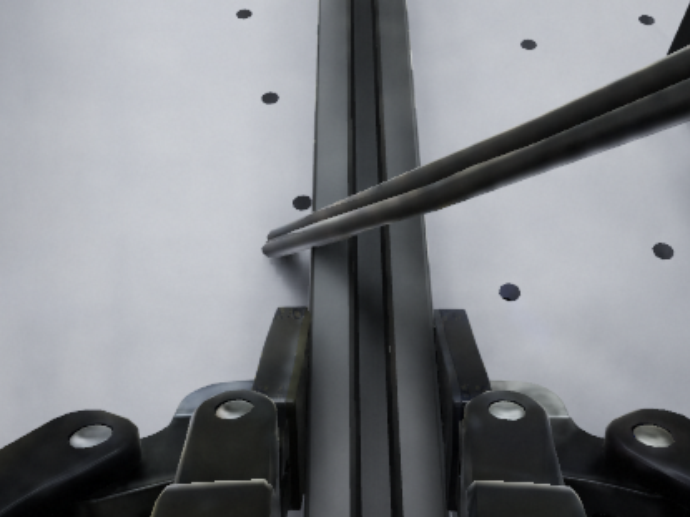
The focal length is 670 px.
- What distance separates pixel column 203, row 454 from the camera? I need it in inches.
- 3.3 in
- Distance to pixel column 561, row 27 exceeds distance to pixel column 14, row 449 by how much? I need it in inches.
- 5.1 in
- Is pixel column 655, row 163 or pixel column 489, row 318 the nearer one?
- pixel column 489, row 318
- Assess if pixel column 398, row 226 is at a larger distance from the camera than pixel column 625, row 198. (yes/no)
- no
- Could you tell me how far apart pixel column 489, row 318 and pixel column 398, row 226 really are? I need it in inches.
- 1.4 in
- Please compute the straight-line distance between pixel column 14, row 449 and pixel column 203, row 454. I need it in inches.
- 1.0 in
